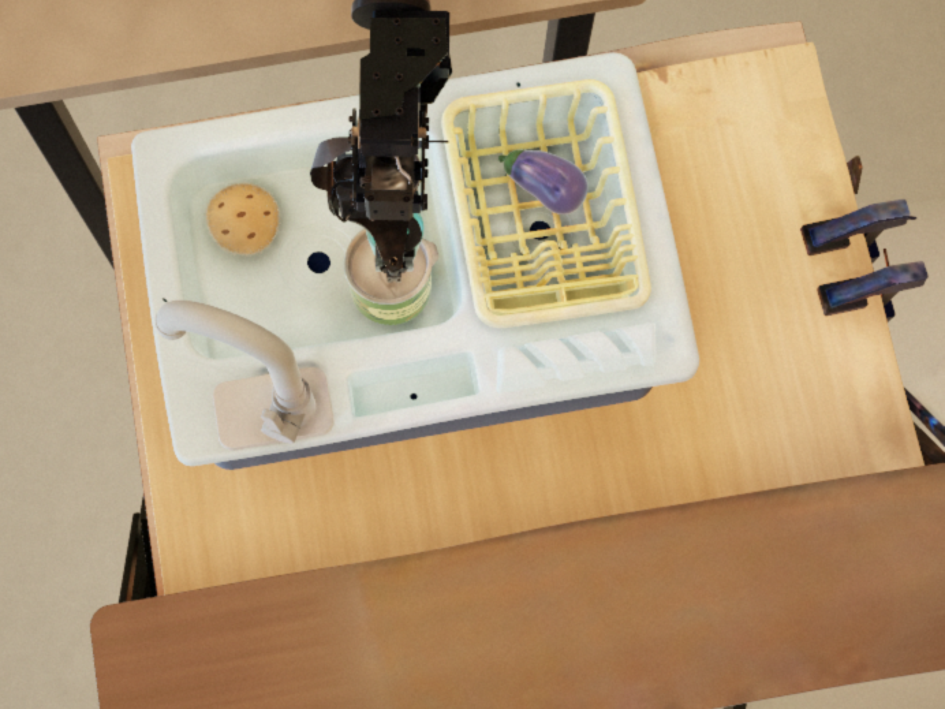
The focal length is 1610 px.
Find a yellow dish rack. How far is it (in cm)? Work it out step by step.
Location: (500, 314)
Edge pixels: (525, 89), (566, 319)
Apparent size = sqrt((566 - 525)^2 + (319 - 89)^2) = 234 px
Real size: about 18.3 cm
Distance = focal length * real size / apparent size = 1610 * 18.3 / 234 = 125.9 cm
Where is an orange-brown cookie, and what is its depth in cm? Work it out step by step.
Location: (230, 209)
Edge pixels: (225, 187), (263, 251)
Apparent size = sqrt((263 - 225)^2 + (251 - 187)^2) = 74 px
Real size: about 5.8 cm
Distance = focal length * real size / apparent size = 1610 * 5.8 / 74 = 126.2 cm
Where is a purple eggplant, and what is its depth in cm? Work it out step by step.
Location: (568, 194)
Edge pixels: (516, 150), (581, 203)
Apparent size = sqrt((581 - 516)^2 + (203 - 150)^2) = 84 px
Real size: about 6.6 cm
Distance = focal length * real size / apparent size = 1610 * 6.6 / 84 = 126.5 cm
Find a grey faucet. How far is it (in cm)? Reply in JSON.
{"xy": [290, 398], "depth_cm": 109.9}
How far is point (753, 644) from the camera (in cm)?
111.4
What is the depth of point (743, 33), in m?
1.347
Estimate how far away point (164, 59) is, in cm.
135.4
